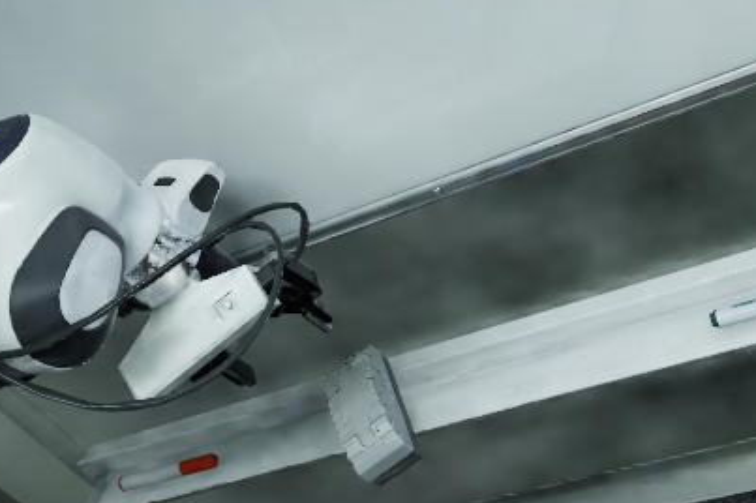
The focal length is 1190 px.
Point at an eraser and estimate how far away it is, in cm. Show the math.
Pixel: (372, 421)
Edge pixels: (335, 429), (404, 404)
Apparent size = sqrt((404 - 335)^2 + (429 - 404)^2) = 73 px
True size ≈ 7.3 cm
Distance from the camera = focal length * true size / apparent size = 1190 * 7.3 / 73 = 119.0 cm
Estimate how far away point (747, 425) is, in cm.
166.1
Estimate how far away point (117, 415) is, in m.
1.835
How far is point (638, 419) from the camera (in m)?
1.683
